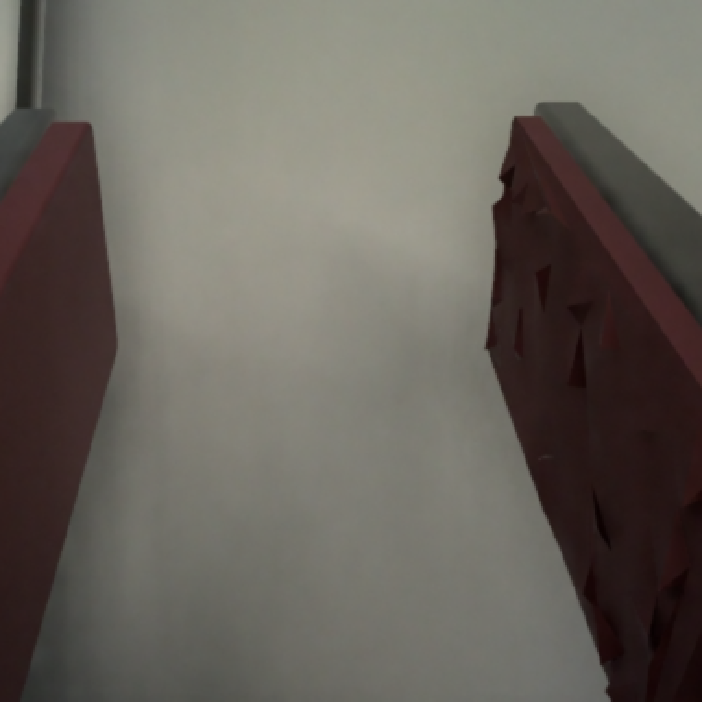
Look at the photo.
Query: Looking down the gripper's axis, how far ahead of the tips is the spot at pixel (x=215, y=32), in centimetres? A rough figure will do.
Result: 4
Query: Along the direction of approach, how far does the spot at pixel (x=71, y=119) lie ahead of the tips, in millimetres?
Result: 31
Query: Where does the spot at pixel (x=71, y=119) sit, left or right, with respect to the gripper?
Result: left
